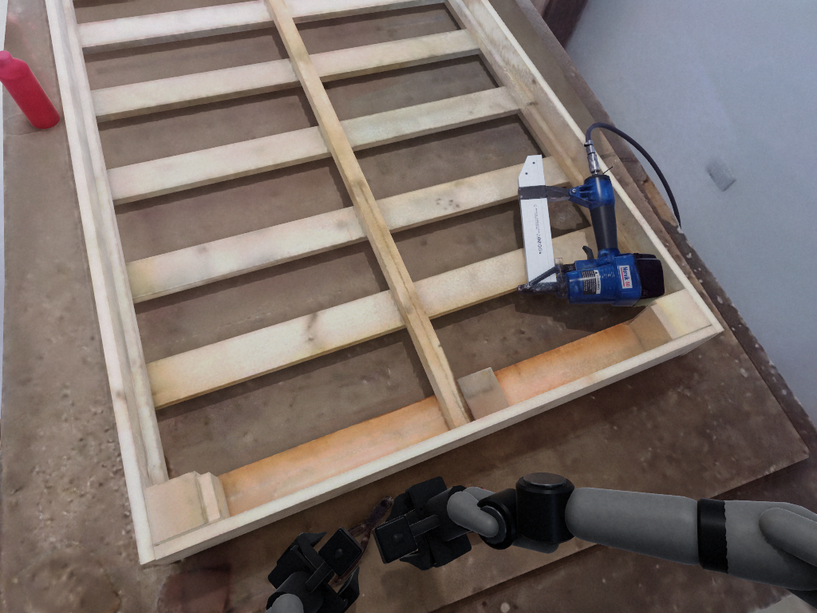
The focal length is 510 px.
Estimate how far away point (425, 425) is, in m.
0.894
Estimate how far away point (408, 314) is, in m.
0.946
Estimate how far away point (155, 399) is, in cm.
86.5
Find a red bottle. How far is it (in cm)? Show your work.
Location: (24, 85)
Edge pixels: (12, 98), (38, 80)
Size in the image = sqrt((38 - 12)**2 + (98 - 80)**2) = 32 px
Real size ~ 6.4 cm
Distance = focal length * real size / size in the image = 510 * 6.4 / 32 = 102.0 cm
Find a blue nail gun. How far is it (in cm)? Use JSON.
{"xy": [597, 192], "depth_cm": 106.1}
